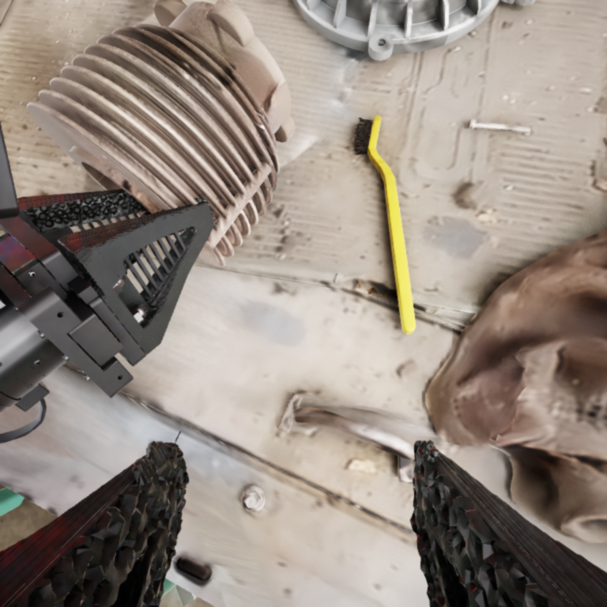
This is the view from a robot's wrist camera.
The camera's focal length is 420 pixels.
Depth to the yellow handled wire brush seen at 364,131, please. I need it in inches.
13 inches
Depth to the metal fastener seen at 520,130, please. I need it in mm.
319 millimeters
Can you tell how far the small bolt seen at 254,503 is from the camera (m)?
0.26 meters
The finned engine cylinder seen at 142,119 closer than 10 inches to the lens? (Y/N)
Y
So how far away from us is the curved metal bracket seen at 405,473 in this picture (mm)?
260 millimeters
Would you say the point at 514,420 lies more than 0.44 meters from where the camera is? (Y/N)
N
